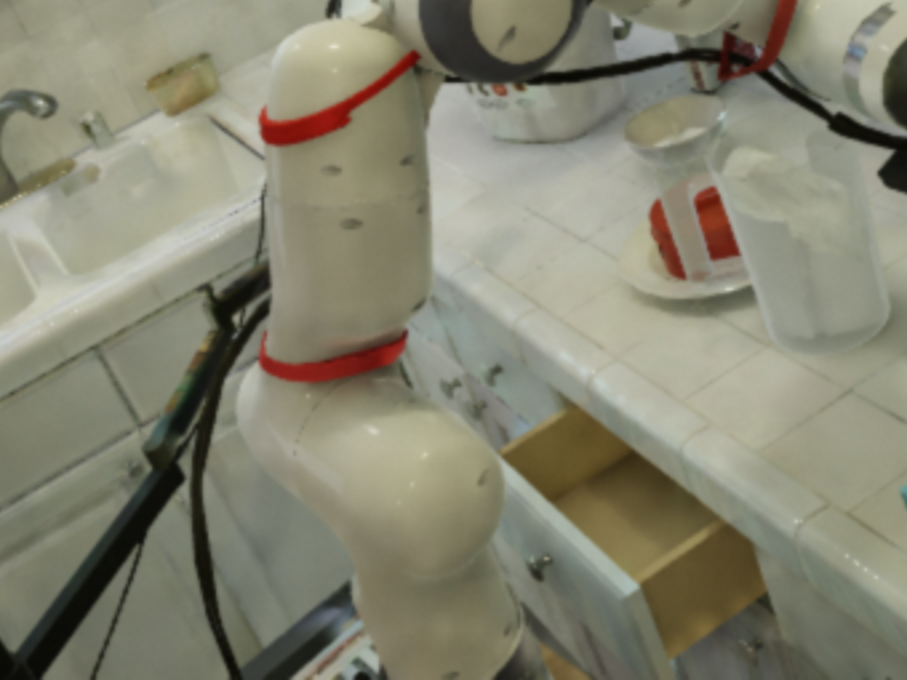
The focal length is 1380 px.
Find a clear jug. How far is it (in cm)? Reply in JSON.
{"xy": [814, 292], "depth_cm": 123.9}
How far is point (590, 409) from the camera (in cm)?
141.0
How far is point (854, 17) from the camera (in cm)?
107.1
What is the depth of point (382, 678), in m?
1.051
